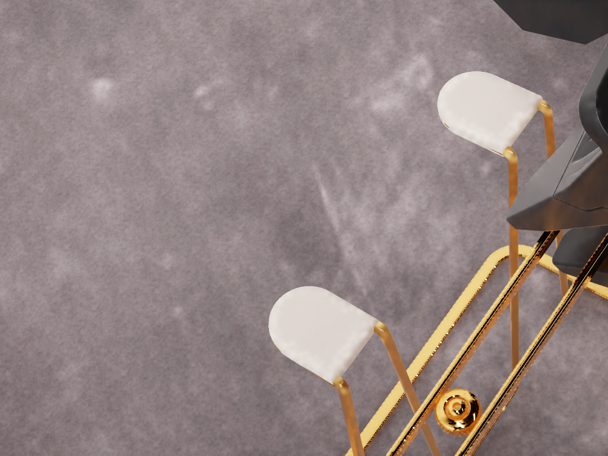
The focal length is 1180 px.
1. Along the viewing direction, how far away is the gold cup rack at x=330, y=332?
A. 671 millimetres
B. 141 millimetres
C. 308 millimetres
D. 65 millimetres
C
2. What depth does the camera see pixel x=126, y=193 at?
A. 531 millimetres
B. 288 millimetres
A
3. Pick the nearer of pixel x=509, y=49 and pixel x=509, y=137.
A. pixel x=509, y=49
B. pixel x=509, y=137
B
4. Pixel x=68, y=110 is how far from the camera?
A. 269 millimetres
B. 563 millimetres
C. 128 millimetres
B
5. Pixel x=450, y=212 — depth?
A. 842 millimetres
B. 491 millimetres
B
